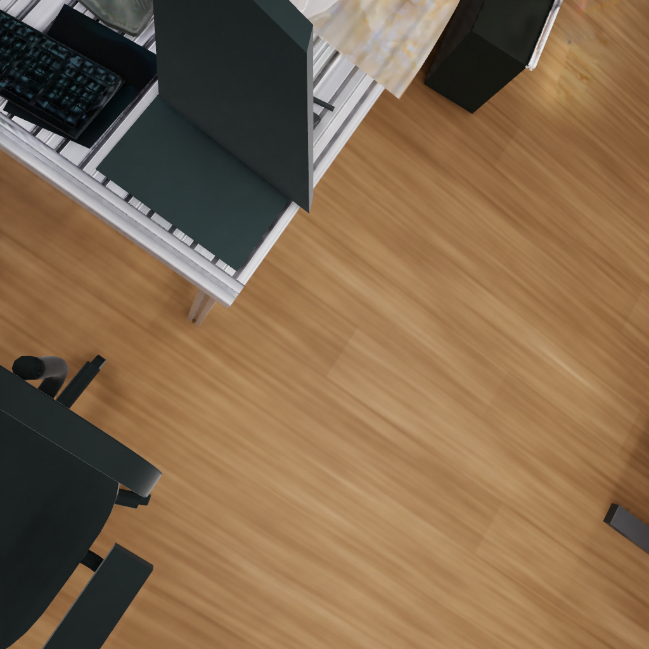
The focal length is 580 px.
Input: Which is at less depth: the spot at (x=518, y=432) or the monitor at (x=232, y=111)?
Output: The monitor at (x=232, y=111).
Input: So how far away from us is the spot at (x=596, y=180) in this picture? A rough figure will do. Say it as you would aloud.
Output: Two hundred five centimetres.
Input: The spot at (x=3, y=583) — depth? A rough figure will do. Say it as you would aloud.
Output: One hundred four centimetres.
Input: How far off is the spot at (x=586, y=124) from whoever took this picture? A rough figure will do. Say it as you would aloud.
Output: Two hundred six centimetres.
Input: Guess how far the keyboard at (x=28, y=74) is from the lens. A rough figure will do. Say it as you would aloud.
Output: Eighty-five centimetres.
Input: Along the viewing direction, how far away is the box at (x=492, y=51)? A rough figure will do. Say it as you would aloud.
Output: One hundred sixty-four centimetres.
